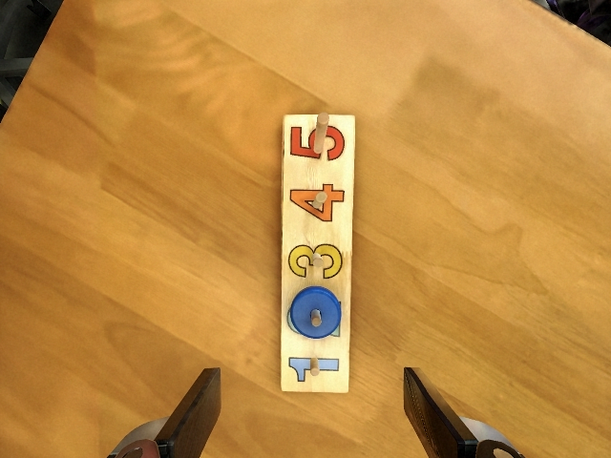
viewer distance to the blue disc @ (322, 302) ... 17 centimeters
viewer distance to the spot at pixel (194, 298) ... 19 centimeters
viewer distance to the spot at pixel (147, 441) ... 7 centimeters
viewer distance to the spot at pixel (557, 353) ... 19 centimeters
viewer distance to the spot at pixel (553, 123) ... 18 centimeters
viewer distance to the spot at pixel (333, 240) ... 18 centimeters
